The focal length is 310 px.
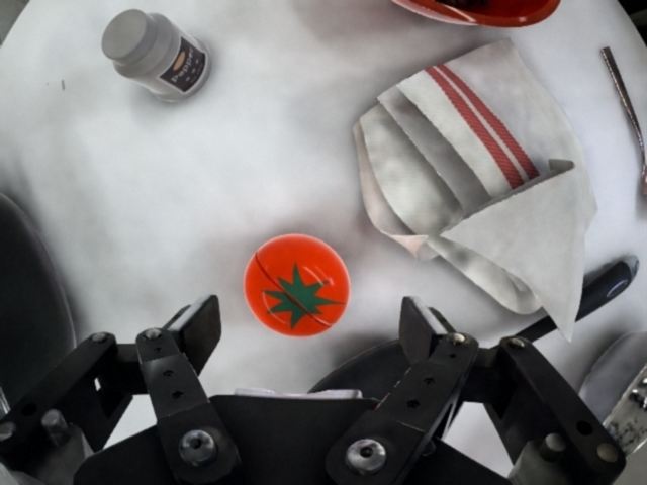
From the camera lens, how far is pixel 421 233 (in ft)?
0.563

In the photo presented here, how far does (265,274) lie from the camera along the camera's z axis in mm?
157

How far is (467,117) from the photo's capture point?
137 millimetres

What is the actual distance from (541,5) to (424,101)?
10.7 centimetres

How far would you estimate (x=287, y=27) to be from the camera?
163 mm

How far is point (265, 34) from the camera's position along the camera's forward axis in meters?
0.164

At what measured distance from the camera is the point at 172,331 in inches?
3.68

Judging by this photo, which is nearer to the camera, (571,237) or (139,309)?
(571,237)

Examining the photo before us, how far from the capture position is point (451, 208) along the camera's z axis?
0.566 ft

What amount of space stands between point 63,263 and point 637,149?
52.0cm

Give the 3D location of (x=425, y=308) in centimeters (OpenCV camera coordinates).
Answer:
(3.9, 2.5, 11.3)

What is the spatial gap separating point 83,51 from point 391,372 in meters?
0.344

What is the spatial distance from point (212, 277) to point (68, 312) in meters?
0.147

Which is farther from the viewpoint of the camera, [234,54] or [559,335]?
[559,335]

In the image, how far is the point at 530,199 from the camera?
0.411 ft

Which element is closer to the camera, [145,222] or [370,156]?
[370,156]

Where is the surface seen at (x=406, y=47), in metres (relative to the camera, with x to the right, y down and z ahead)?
(0.053, -0.123, 0.167)
